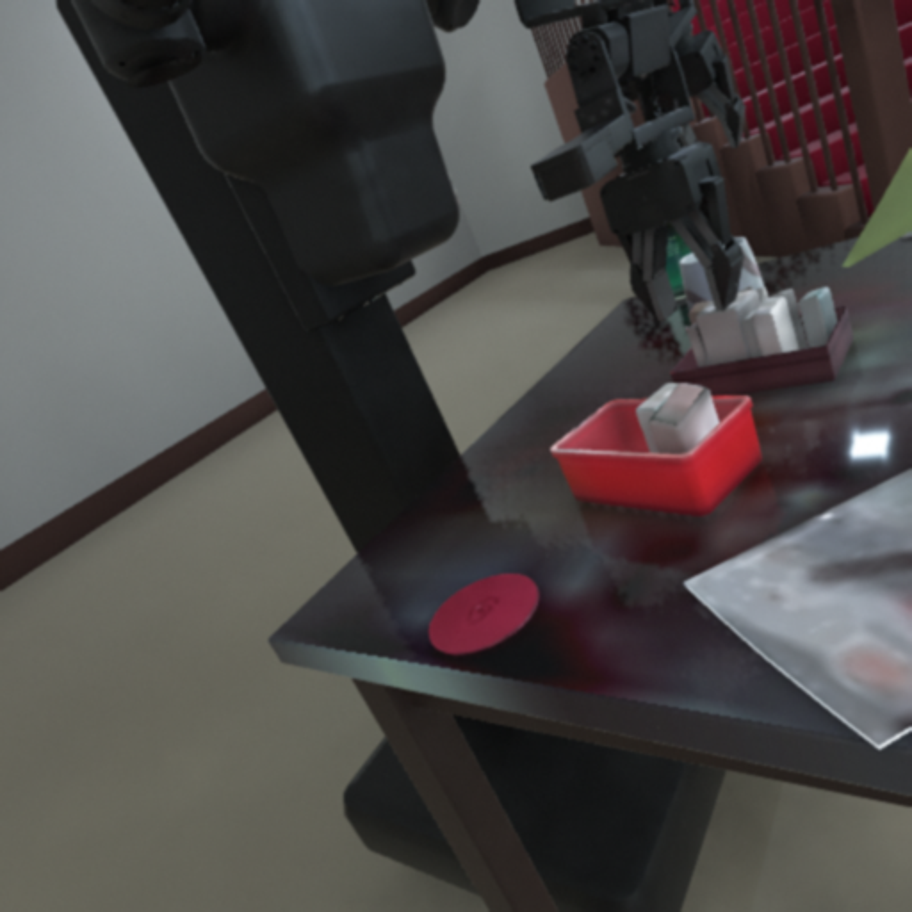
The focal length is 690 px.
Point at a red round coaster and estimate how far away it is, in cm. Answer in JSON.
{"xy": [508, 611], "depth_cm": 50.7}
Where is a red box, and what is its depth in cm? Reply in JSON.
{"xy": [724, 462], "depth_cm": 52.1}
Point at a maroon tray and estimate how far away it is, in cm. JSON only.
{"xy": [806, 367], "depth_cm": 63.1}
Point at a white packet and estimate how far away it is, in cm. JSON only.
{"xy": [724, 348], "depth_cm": 67.5}
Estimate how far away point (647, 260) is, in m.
0.60
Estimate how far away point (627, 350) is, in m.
0.96
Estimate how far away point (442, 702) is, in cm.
60.5
